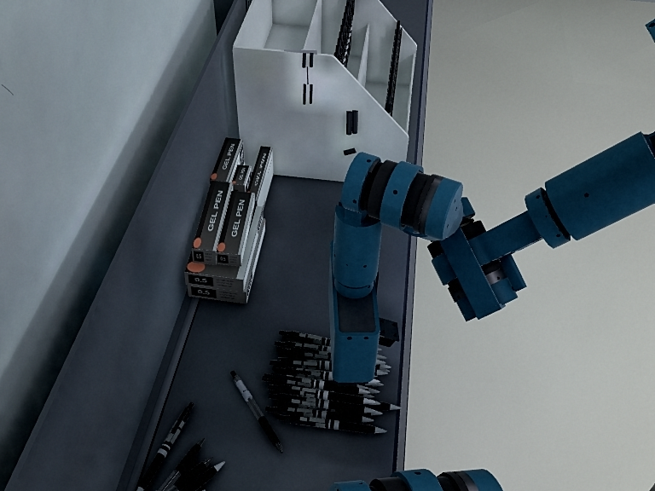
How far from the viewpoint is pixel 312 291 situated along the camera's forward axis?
3.630ft

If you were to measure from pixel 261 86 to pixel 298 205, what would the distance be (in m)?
0.209

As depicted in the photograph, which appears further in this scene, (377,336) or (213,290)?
(213,290)

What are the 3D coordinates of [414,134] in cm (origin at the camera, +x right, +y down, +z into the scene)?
(16.5, -21.2, 138.5)

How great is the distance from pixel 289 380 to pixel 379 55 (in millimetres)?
733

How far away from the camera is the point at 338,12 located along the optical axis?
1367 mm

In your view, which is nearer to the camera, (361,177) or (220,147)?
(361,177)

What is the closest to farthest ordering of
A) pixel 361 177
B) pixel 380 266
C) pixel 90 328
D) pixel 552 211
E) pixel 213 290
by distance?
pixel 361 177
pixel 90 328
pixel 552 211
pixel 213 290
pixel 380 266

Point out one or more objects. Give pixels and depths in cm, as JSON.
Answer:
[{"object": "pen box", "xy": [240, 205], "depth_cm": 111.6}, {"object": "black pen", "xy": [158, 458], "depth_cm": 89.8}]

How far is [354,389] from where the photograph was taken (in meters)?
0.958

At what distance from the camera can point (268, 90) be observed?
3.827ft

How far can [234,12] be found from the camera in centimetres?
120.5

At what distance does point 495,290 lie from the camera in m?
0.907

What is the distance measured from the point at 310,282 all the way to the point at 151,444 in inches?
13.36

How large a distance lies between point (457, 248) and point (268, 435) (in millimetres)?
336

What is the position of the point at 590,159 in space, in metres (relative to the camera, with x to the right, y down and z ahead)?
(0.309, -0.101, 0.855)

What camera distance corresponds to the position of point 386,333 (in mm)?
841

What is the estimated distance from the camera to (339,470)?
2.965 feet
